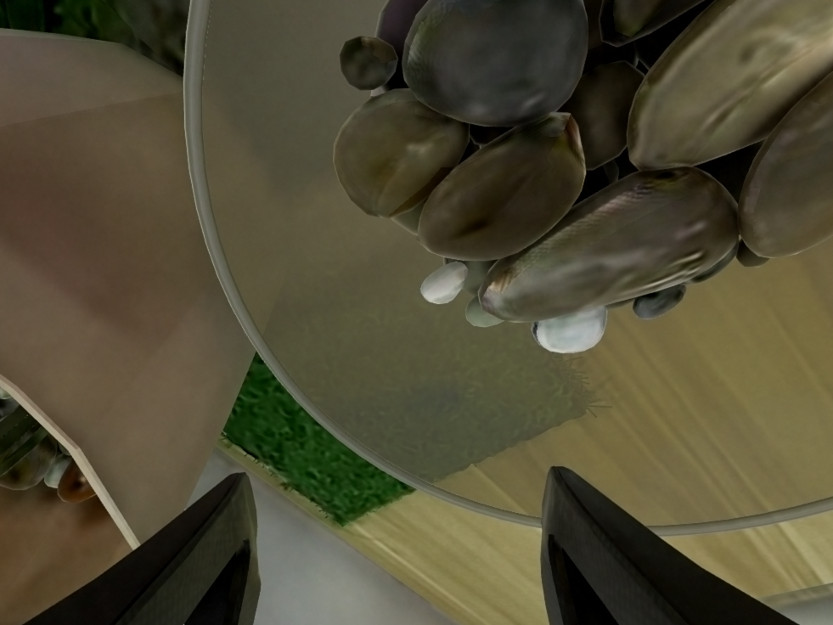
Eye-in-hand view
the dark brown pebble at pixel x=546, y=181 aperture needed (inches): 1.1
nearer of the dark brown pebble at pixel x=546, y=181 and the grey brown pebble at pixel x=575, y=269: dark brown pebble
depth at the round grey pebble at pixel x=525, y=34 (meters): 0.111
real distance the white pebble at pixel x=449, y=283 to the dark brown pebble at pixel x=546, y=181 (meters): 0.059
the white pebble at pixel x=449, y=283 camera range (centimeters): 17.7
